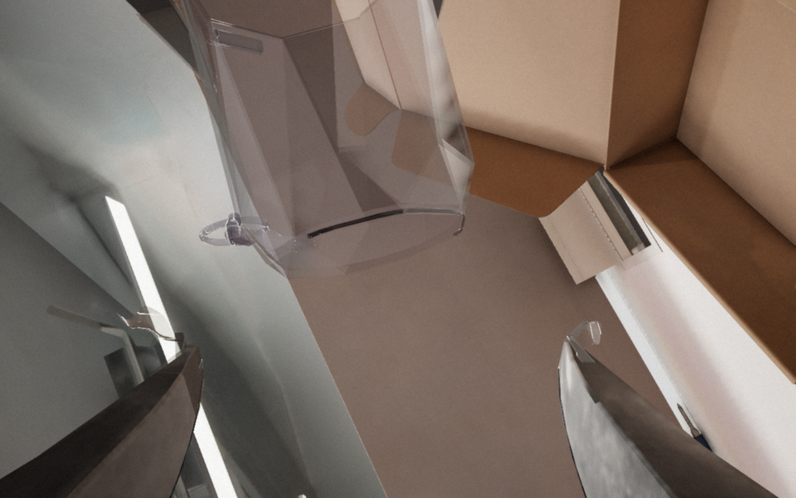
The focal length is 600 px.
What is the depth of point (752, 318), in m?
0.35
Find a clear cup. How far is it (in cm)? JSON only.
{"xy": [306, 140], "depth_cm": 15.0}
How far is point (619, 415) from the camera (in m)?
0.11
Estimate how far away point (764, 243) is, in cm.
37.8
